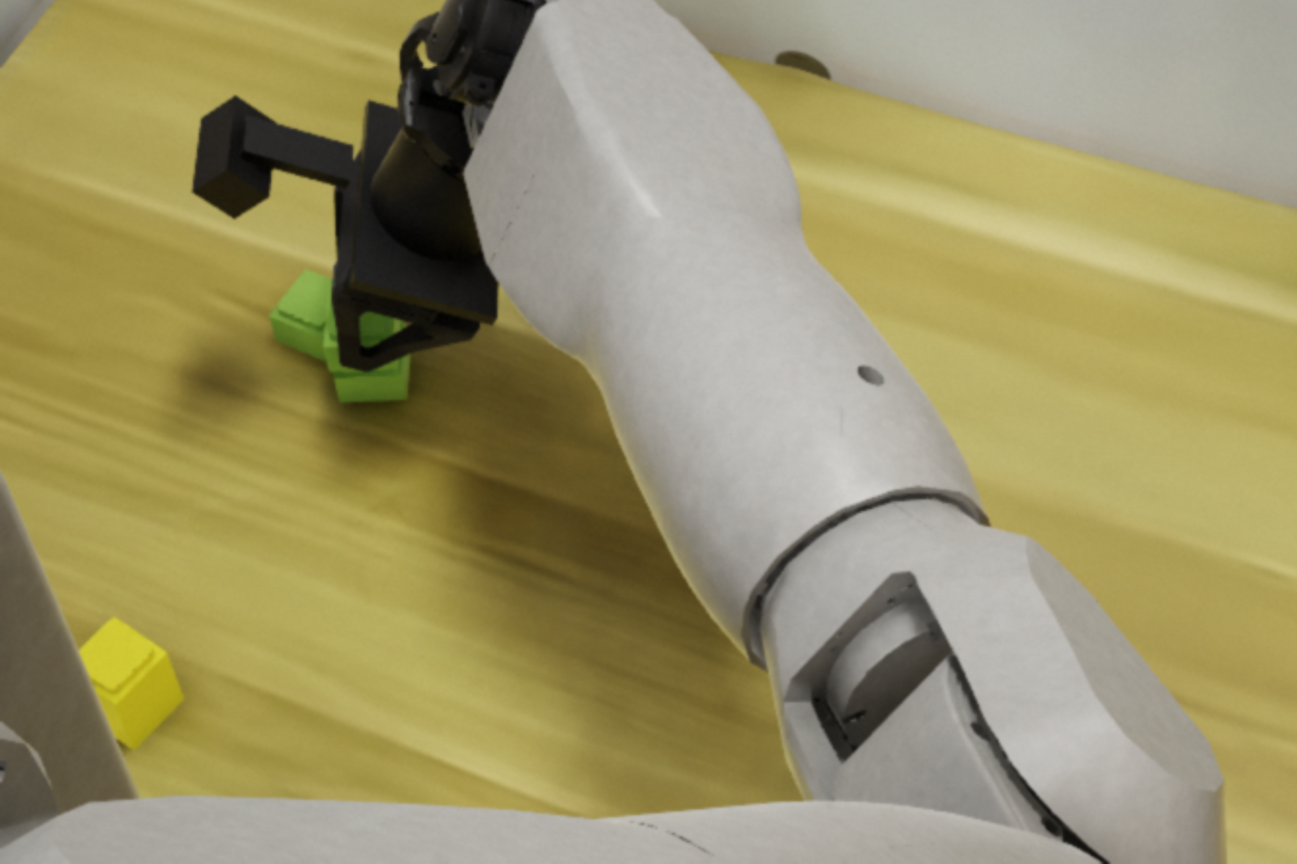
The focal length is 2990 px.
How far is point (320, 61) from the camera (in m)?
1.53
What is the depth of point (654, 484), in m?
1.04
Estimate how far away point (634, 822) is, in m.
0.69
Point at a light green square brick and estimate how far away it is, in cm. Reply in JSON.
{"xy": [383, 387], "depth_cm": 138.6}
